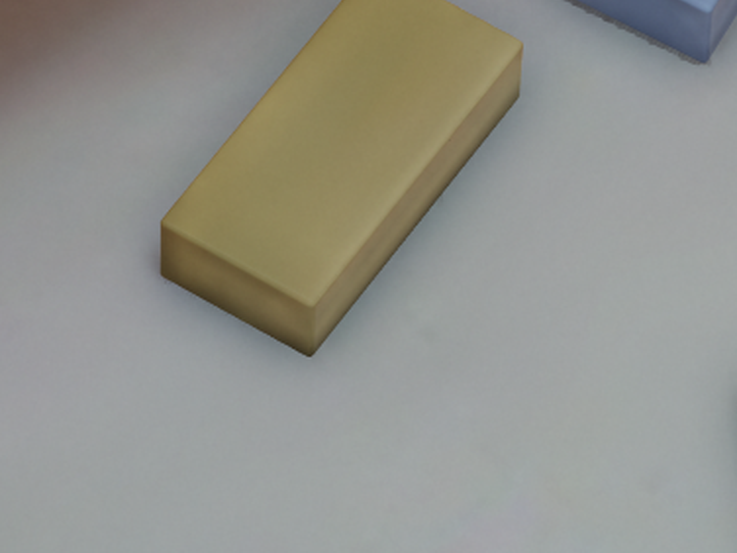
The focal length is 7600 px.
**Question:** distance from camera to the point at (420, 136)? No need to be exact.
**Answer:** 112 centimeters

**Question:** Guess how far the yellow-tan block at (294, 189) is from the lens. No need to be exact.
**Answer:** 112 centimeters

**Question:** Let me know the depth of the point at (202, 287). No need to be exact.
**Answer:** 112 centimeters

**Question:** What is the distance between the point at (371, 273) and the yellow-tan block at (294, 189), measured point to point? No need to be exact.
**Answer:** 2 centimeters

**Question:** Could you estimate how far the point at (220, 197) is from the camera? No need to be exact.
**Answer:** 111 centimeters

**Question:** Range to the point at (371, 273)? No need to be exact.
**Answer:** 112 centimeters

